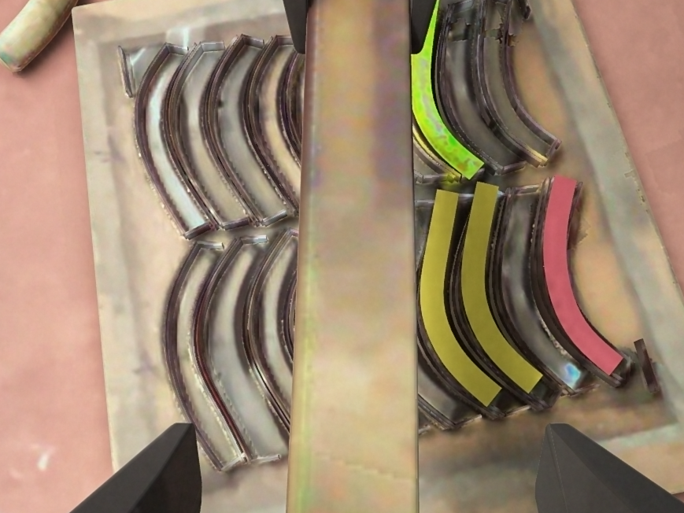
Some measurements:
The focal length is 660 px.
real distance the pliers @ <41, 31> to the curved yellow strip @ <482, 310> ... 23.3 centimetres
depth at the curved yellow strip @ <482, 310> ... 25.1 centimetres
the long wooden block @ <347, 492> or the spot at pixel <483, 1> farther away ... the spot at pixel <483, 1>
